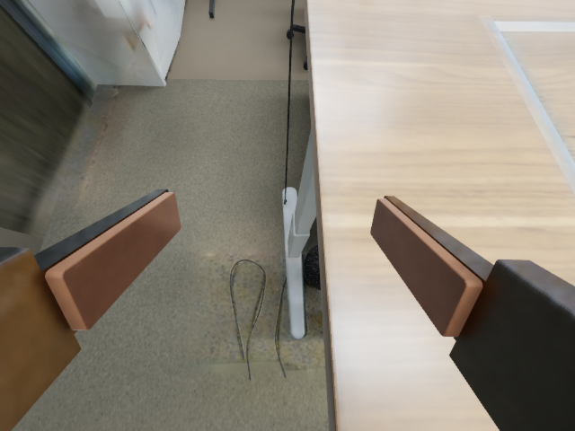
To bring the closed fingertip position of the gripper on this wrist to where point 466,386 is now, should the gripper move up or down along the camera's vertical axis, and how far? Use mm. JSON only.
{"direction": "down", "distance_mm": 103}

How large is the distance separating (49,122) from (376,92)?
150.3cm

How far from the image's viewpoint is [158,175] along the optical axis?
1.156 m

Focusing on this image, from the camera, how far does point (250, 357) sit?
34.81 inches

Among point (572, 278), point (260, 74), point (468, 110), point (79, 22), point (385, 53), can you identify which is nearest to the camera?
point (572, 278)

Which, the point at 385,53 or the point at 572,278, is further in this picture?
the point at 385,53

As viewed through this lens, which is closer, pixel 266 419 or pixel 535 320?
pixel 535 320

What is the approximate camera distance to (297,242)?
0.739 meters

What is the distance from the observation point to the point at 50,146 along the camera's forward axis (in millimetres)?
1062

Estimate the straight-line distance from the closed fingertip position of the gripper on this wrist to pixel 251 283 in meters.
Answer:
0.958

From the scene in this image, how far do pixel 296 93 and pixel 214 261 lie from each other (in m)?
1.095

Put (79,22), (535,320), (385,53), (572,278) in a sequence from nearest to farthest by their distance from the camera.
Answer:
1. (535,320)
2. (572,278)
3. (385,53)
4. (79,22)

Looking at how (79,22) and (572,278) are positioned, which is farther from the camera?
(79,22)

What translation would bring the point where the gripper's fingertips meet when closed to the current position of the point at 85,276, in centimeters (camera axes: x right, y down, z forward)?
(-3.7, 1.3, -4.1)

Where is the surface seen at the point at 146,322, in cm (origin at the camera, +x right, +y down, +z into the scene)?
(-57.2, 43.6, 91.5)

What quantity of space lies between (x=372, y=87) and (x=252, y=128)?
1159mm

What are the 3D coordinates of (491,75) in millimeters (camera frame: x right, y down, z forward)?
(210, -144, 235)

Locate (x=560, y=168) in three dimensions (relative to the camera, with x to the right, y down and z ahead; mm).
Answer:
(234, -40, 196)

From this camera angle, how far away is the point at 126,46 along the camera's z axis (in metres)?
1.159

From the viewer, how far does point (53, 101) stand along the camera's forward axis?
3.542 feet

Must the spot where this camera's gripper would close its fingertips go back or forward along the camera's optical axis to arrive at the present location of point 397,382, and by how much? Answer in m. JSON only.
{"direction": "forward", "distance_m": 0.049}

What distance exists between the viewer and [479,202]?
18.1 centimetres

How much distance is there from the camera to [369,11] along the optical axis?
0.876 ft

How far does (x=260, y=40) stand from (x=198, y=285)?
1622 mm

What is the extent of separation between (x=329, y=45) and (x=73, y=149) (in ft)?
4.938

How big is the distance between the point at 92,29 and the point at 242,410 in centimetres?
180.6

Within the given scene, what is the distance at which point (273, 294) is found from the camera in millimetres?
970
